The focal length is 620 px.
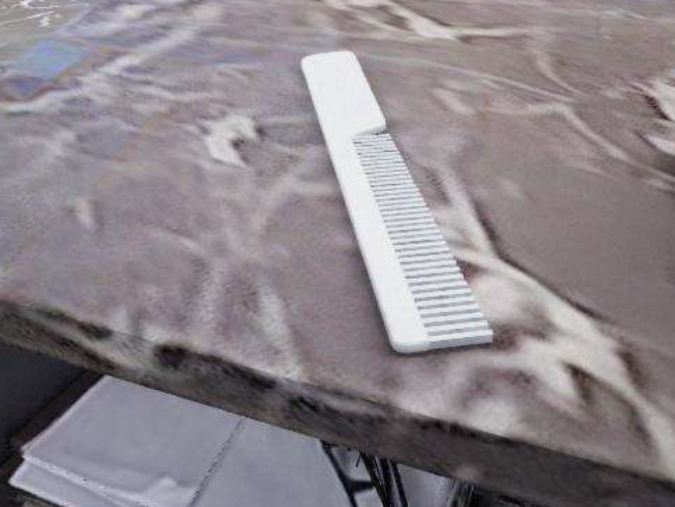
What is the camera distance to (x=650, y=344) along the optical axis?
0.386ft

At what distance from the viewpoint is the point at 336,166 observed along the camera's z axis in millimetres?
176

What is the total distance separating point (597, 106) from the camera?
21.7 cm

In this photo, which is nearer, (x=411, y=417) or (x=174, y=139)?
(x=411, y=417)

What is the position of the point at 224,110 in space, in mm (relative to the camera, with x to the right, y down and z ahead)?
(-41, -51, 224)

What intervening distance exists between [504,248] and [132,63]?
20.0 centimetres

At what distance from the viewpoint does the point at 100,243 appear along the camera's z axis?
0.501ft

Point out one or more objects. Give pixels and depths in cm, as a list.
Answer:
- white comb (366, 176): 17.1 cm

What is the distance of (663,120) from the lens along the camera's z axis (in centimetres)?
20.6

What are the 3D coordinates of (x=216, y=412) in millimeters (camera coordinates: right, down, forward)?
(-93, 123, 479)

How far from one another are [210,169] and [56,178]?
0.045 metres

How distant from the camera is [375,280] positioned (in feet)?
0.429

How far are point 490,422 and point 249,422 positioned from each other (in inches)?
15.50

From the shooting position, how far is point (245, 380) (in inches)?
4.66

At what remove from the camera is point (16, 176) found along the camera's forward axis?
0.185 m

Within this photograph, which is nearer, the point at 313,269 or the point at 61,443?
the point at 313,269

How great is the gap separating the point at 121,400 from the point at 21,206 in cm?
35.8

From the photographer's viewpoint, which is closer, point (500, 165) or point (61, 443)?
point (500, 165)
